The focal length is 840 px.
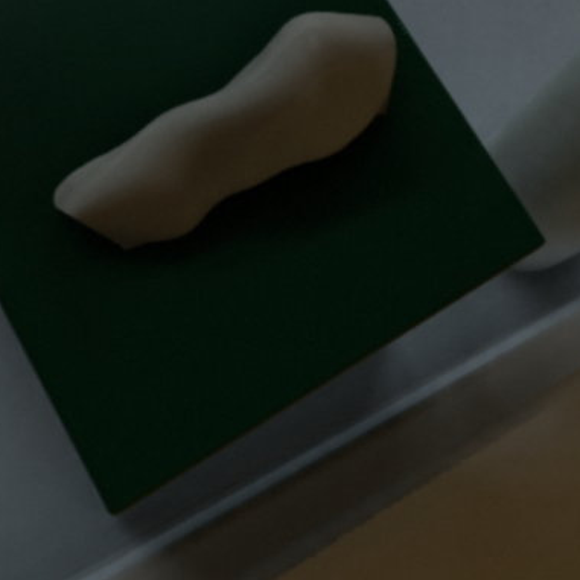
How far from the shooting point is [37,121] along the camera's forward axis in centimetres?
17.7

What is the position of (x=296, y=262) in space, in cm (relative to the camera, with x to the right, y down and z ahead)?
(0.1, -0.6, 18.2)

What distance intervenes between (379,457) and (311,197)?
0.094 meters

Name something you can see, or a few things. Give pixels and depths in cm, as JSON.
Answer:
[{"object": "green tissue box", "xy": [151, 402], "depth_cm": 16.9}]

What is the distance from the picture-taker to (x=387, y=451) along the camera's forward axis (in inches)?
9.79

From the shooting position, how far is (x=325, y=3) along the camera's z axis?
20.0cm

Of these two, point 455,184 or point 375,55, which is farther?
point 455,184

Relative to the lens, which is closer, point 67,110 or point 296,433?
point 67,110

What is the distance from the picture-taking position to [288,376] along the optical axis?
176 mm

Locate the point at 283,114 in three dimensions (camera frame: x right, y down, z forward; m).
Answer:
(-0.001, -0.035, 0.164)

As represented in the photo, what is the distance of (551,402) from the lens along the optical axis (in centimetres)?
23.5

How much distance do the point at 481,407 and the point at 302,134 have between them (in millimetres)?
123

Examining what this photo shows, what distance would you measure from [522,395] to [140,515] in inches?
4.96

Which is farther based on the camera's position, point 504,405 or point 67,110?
point 504,405

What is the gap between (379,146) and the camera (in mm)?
193

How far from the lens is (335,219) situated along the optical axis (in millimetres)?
187

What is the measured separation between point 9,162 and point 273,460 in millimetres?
152

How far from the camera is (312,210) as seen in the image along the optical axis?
0.610 ft
